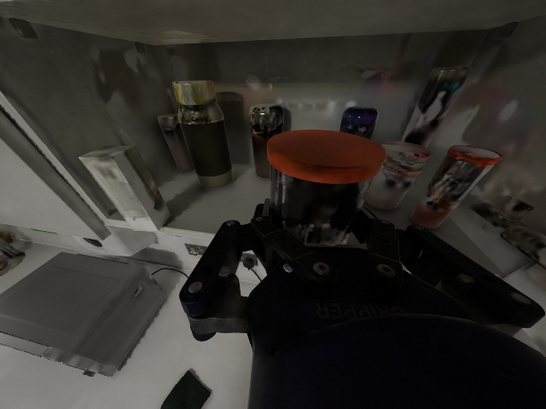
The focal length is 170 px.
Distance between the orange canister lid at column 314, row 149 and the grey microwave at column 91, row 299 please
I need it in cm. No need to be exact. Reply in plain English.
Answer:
Straight line: 89 cm.
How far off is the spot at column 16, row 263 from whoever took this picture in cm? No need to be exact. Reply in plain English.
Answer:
Close to 98 cm.
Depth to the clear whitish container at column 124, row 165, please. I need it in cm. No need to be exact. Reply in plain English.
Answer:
Maybe 20 cm.
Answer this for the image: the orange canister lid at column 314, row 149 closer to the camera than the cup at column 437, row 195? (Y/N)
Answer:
Y
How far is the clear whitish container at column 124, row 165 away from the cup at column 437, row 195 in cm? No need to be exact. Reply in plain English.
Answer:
About 40 cm apart.
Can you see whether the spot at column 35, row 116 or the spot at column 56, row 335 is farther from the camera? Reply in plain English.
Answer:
That would be the spot at column 56, row 335.
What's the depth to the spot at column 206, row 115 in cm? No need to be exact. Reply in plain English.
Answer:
27 cm or so.
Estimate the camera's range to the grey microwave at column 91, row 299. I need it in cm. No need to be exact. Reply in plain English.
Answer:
58 cm or so.
